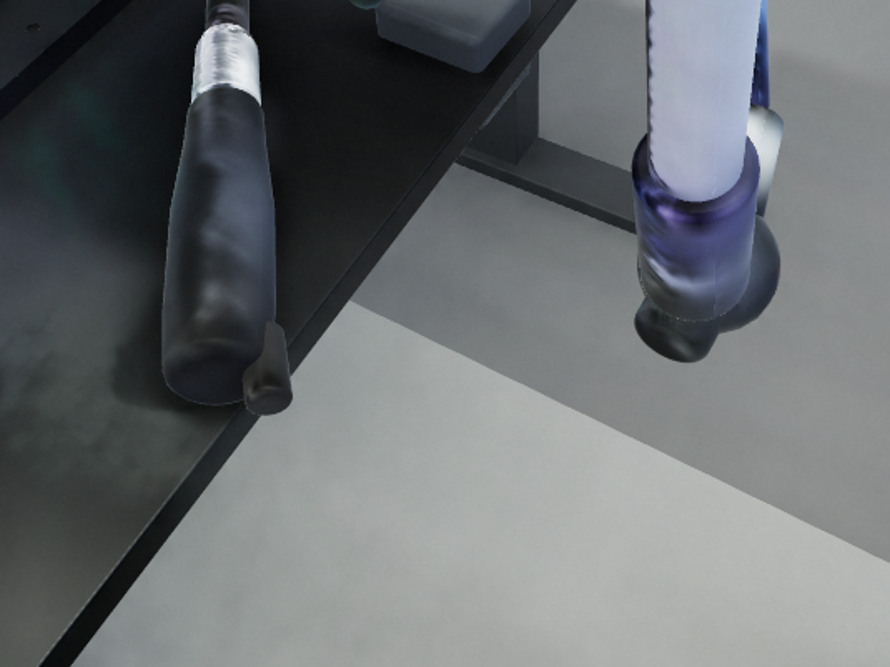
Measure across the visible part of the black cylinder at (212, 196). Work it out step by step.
Real size ≈ 3.3 cm
Edges: (171, 201), (272, 191)
Size in the image = √((272 − 171)² + (201 − 191)²) = 101 px
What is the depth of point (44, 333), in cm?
40.3
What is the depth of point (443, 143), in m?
0.457
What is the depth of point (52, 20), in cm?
49.0
